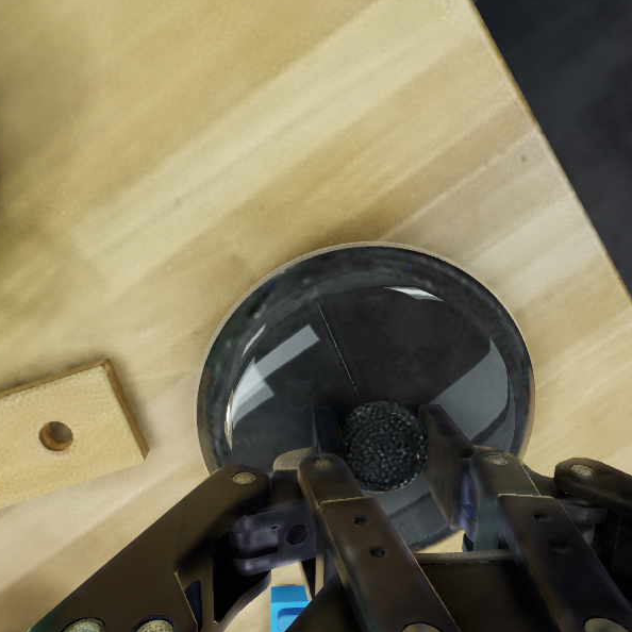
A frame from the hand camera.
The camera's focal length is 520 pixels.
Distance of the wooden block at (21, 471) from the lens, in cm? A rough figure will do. 19 centimeters
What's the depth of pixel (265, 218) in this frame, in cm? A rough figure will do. 19 centimeters
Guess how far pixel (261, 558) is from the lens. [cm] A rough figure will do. 11 centimeters
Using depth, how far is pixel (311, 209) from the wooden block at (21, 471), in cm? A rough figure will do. 15 centimeters
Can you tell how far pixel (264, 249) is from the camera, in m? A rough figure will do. 0.19 meters
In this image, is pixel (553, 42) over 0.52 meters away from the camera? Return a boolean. true
